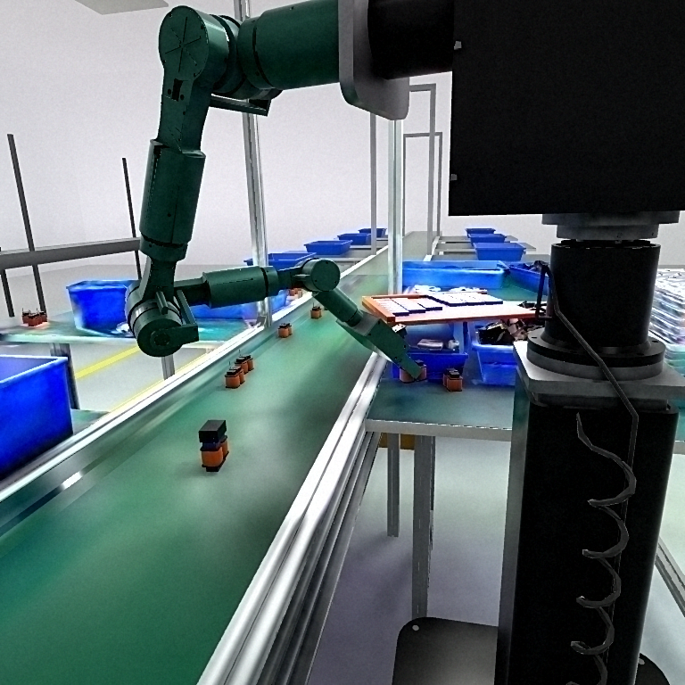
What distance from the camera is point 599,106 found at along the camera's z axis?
410 mm

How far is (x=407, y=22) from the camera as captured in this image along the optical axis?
1.508ft

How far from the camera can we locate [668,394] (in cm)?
46.6

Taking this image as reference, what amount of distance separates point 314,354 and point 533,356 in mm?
880

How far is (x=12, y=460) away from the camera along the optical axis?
765mm

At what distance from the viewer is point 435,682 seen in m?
0.850

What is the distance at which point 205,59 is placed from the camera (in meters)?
0.528

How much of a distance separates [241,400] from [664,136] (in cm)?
85.6

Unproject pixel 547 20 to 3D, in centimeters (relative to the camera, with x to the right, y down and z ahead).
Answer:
(16.8, -26.5, 40.1)

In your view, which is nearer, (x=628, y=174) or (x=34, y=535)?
(x=628, y=174)

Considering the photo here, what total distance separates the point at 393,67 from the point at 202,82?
216mm

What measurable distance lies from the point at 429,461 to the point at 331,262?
1.910 ft

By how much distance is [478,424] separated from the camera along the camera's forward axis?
35.58 inches

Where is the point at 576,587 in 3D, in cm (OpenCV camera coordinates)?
(26.0, 27.2, 54.3)

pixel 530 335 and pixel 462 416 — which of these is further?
pixel 462 416

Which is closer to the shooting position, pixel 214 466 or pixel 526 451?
pixel 526 451

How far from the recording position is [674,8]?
0.382m

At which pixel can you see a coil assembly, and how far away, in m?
(213, 441), 0.746 m
